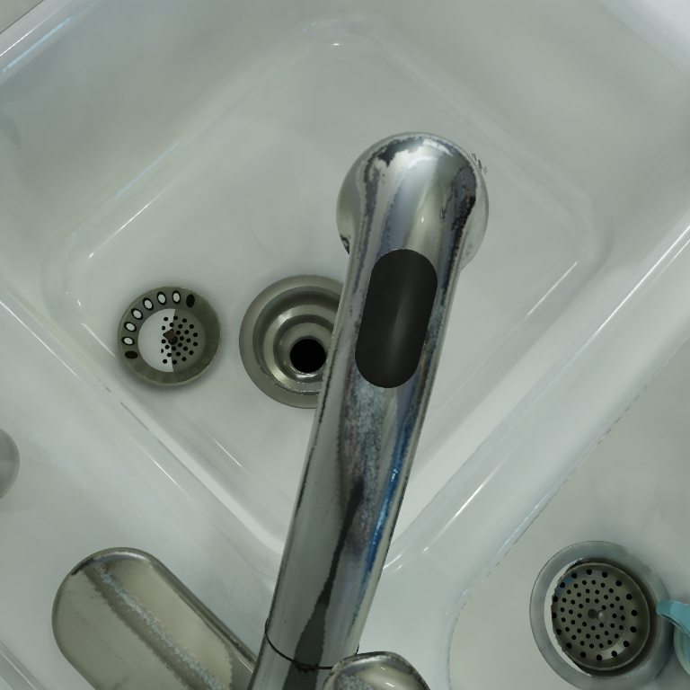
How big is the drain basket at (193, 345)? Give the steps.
Real span ≈ 8.4 cm
Edges: (116, 336), (221, 336)
Span in pixels = 221 - 116 = 105 px
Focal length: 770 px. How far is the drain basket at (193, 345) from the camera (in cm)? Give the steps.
Distance = focal length · real span / span in pixels = 770 · 8.4 / 105 = 61.6 cm
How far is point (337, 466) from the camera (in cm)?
22.3
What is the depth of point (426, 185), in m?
0.239
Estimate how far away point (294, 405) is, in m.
0.634
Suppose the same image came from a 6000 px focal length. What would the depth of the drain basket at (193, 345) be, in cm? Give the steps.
Distance = focal length · real span / span in pixels = 6000 · 8.4 / 105 = 480.0 cm
